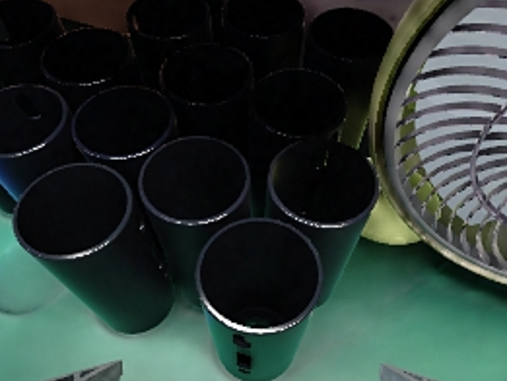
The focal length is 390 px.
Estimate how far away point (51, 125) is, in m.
0.23
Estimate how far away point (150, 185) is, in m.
0.19
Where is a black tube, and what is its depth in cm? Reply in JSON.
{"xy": [272, 288], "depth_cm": 23.0}
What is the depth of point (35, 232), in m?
0.18
